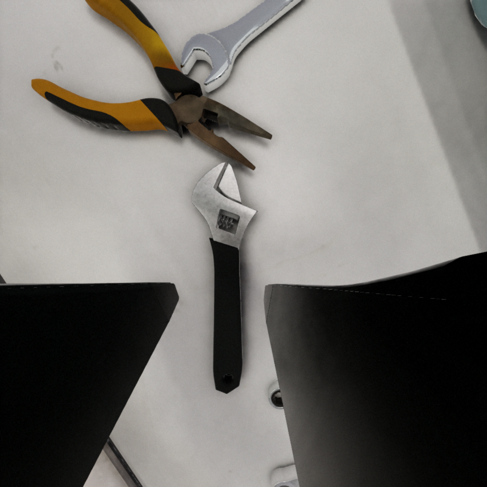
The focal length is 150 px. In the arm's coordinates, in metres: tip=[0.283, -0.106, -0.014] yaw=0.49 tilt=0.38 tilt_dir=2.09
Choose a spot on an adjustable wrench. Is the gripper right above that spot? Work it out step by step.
Adjustable wrench: at (228, 249)
Spot straight below the gripper: (226, 264)
Error right in the image ≈ 0.002 m
Error up in the image ≈ 0.012 m
Image right, in the arm's axes = (cos(yaw), sin(yaw)) = (cos(0.49), sin(0.49)) = (0.882, 0.471)
Image up, in the arm's axes = (-sin(yaw), cos(yaw)) = (-0.471, 0.882)
Move = error right · image right + error up · image up = 0.002 · (0.882, 0.471) + 0.012 · (-0.471, 0.882) = (-0.004, 0.012) m
New position = tip + move = (0.283, -0.106) + (-0.004, 0.012) = (0.279, -0.094) m
Distance to move = √((-0.004)² + 0.012²) = 0.013 m
Lined up (within 0.02 m)? 0.013 < 0.02, so yes
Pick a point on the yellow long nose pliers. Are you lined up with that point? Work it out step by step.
Yellow long nose pliers: at (132, 20)
Spot straight below the gripper: (226, 264)
Error right in the image ≈ -0.061 m
Error up in the image ≈ 0.165 m
Image right, in the arm's axes = (cos(yaw), sin(yaw)) = (cos(0.49), sin(0.49)) = (0.882, 0.471)
Image up, in the arm's axes = (-sin(yaw), cos(yaw)) = (-0.471, 0.882)
Move = error right · image right + error up · image up = -0.061 · (0.882, 0.471) + 0.165 · (-0.471, 0.882) = (-0.132, 0.117) m
New position = tip + move = (0.283, -0.106) + (-0.132, 0.117) = (0.151, 0.011) m
Distance to move = √((-0.132)² + 0.117²) = 0.176 m
Lined up (within 0.02 m)? 0.176 ≥ 0.02, so no
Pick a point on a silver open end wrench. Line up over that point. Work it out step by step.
Silver open end wrench: at (229, 42)
Spot straight below the gripper: (226, 264)
Error right in the image ≈ 0.003 m
Error up in the image ≈ 0.158 m
Image right, in the arm's axes = (cos(yaw), sin(yaw)) = (cos(0.49), sin(0.49)) = (0.882, 0.471)
Image up, in the arm's axes = (-sin(yaw), cos(yaw)) = (-0.471, 0.882)
Move = error right · image right + error up · image up = 0.003 · (0.882, 0.471) + 0.158 · (-0.471, 0.882) = (-0.072, 0.141) m
New position = tip + move = (0.283, -0.106) + (-0.072, 0.141) = (0.211, 0.035) m
Distance to move = √((-0.072)² + 0.141²) = 0.158 m
Lined up before the move (within 0.02 m)? 0.158 ≥ 0.02, so no
